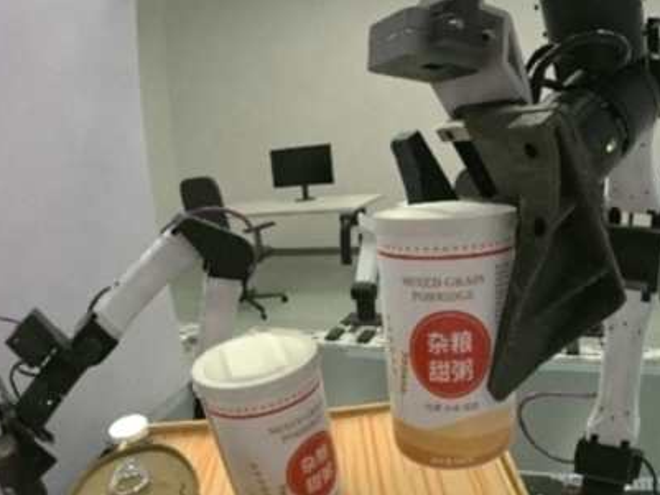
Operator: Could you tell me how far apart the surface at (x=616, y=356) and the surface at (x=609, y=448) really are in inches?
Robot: 4.7 inches
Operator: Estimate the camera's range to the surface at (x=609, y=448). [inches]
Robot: 18.9 inches
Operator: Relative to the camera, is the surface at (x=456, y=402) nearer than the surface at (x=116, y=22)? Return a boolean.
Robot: true
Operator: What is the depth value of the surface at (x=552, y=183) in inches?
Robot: 6.9 inches
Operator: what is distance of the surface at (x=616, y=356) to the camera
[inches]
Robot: 18.4 inches
